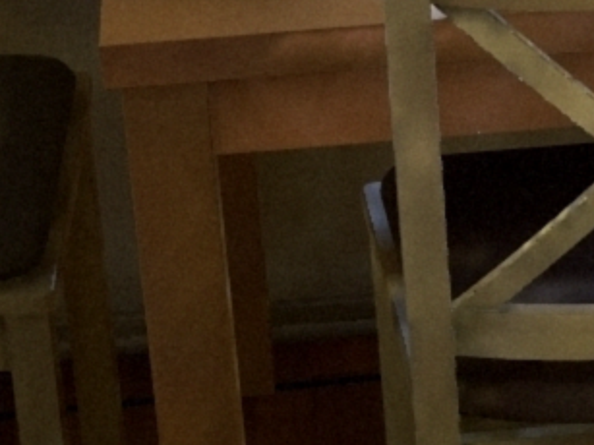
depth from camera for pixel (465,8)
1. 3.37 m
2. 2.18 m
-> 1
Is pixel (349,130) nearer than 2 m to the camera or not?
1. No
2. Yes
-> 1
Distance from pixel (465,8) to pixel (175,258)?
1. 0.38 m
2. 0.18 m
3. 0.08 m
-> 1
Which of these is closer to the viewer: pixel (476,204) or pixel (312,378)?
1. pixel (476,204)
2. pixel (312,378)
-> 1
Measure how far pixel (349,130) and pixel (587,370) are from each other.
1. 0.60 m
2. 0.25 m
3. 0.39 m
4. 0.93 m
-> 2
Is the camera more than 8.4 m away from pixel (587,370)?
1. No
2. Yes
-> 1
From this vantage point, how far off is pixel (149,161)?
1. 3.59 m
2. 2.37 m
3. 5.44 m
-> 1
